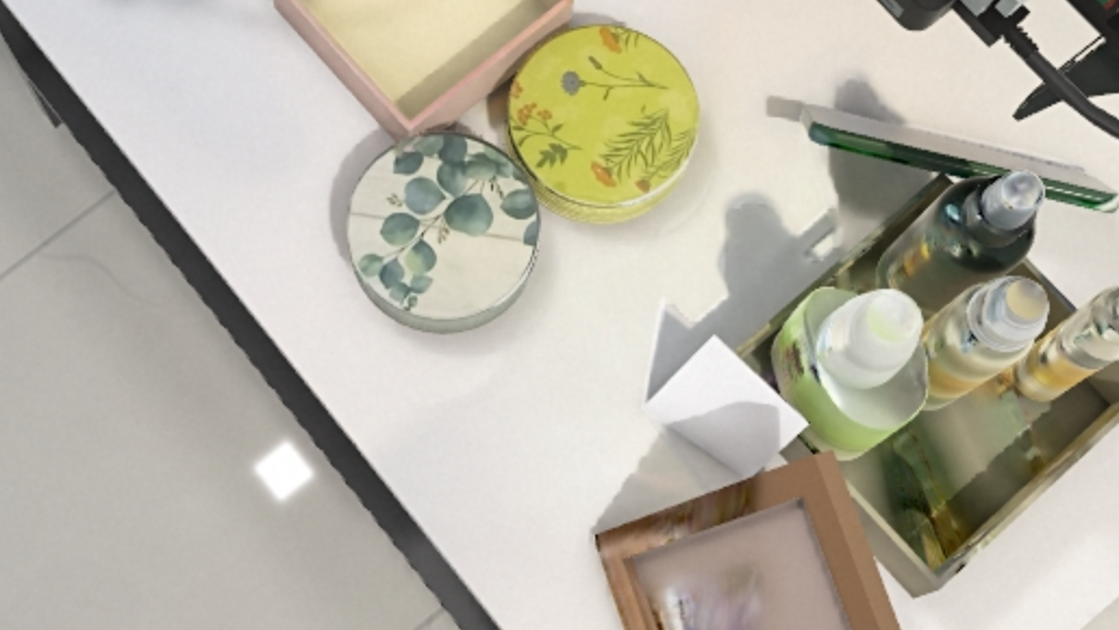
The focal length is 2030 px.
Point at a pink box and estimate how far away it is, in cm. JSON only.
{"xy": [422, 1], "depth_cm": 112.5}
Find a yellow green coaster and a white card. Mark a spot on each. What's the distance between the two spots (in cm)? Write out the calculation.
Yellow green coaster: pixel (620, 142), depth ≈ 106.6 cm
White card: pixel (746, 407), depth ≈ 100.9 cm
Difference across the image ≈ 14.2 cm
Depth difference = 106.6 − 100.9 = 5.7 cm
Total distance = √(difference across the image² + depth difference²) = √(14.2² + 5.7²) = 15.3 cm
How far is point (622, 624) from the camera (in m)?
1.02
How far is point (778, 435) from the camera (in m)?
1.00
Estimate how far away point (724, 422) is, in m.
1.03
